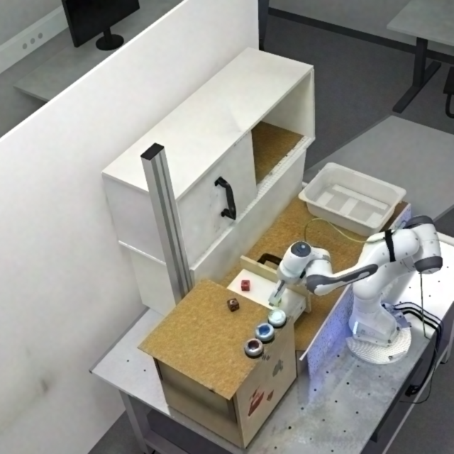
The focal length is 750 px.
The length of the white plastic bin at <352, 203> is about 1.3 ft.
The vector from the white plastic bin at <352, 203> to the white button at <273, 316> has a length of 3.1 ft.
